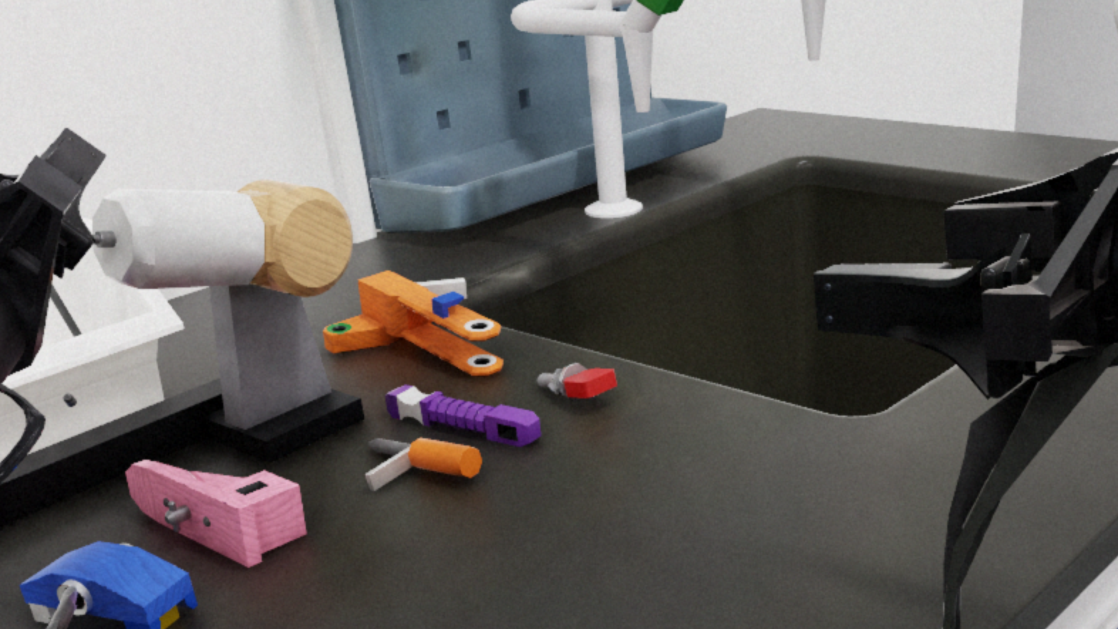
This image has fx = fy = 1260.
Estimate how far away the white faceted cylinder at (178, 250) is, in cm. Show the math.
True span ≈ 4.7 cm
Edge pixels: (178, 191), (178, 287)
Span in the image = 287 - 191 = 96 px
Depth = focal length · true span / span in the image = 1260 · 4.7 / 96 = 61.7 cm
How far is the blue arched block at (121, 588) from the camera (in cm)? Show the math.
True span ≈ 7.5 cm
Edge pixels: (34, 574), (196, 601)
Span in the image = √((196 - 34)² + (601 - 574)²) = 164 px
Depth = focal length · true span / span in the image = 1260 · 7.5 / 164 = 57.6 cm
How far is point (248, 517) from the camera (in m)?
0.610
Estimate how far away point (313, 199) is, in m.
0.659
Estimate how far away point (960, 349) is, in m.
0.390
